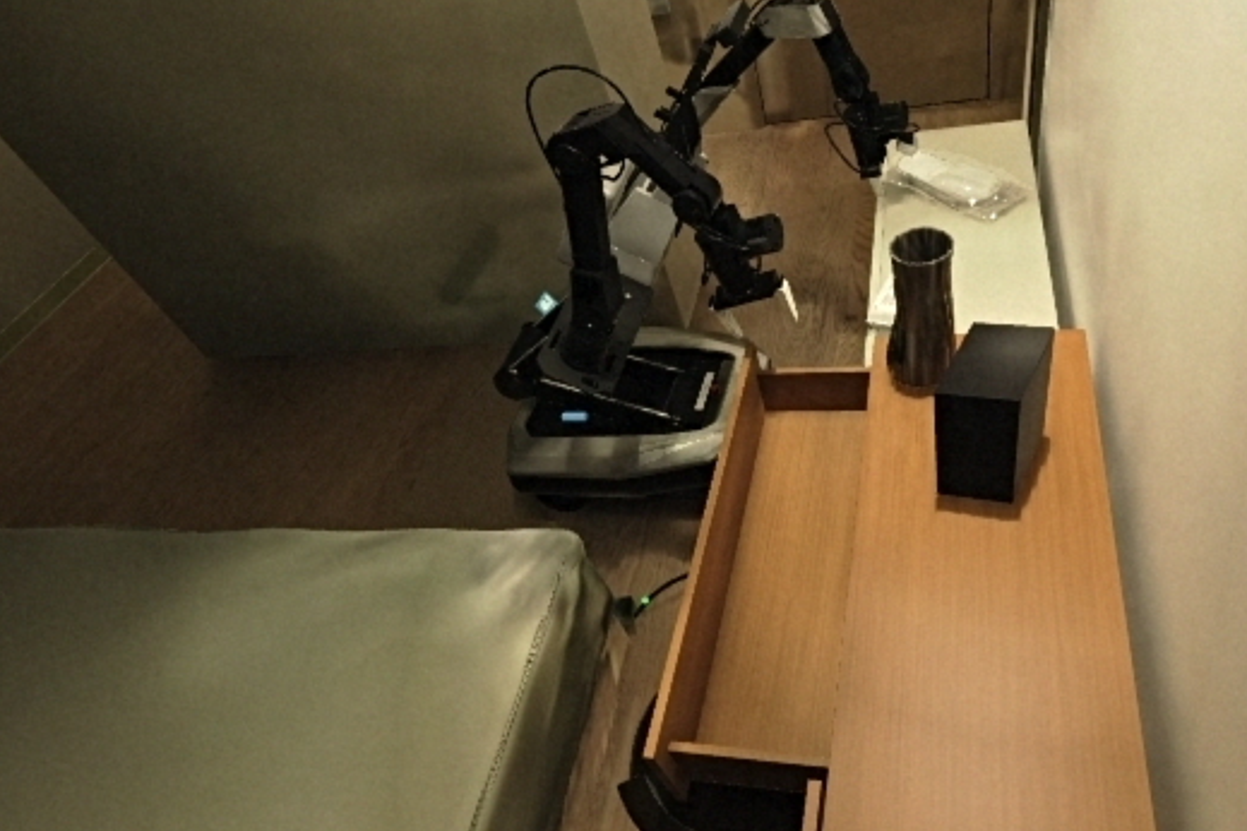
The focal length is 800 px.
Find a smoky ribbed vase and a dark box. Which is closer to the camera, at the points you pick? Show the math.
Smoky ribbed vase: pixel (919, 284), depth ~ 105.3 cm
Dark box: pixel (988, 366), depth ~ 94.7 cm
Comparison: 94.7 < 105.3
Closer: dark box
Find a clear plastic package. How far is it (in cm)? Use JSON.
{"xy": [935, 166], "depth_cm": 182.7}
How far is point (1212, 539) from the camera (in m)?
0.718
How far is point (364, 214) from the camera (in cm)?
237.9
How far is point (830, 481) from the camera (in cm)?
129.7
